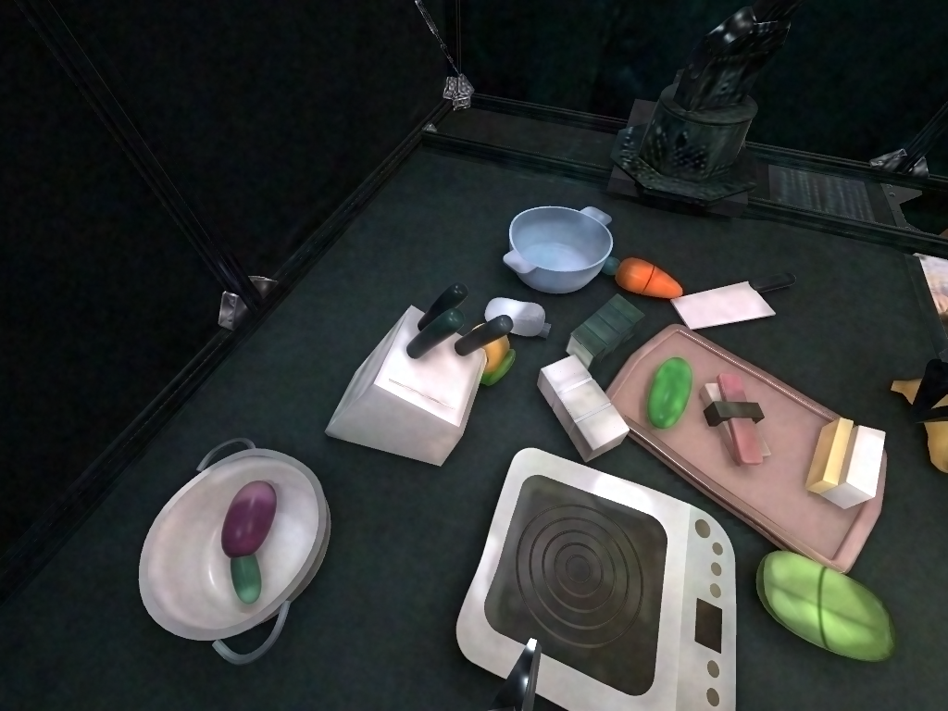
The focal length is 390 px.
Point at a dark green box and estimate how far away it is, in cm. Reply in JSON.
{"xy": [592, 333], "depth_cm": 41.0}
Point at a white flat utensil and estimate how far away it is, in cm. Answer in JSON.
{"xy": [741, 309], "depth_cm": 46.0}
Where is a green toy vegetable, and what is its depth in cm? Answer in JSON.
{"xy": [818, 588], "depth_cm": 28.6}
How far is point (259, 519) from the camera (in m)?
0.305
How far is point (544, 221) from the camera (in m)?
0.512
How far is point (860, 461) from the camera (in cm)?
31.9
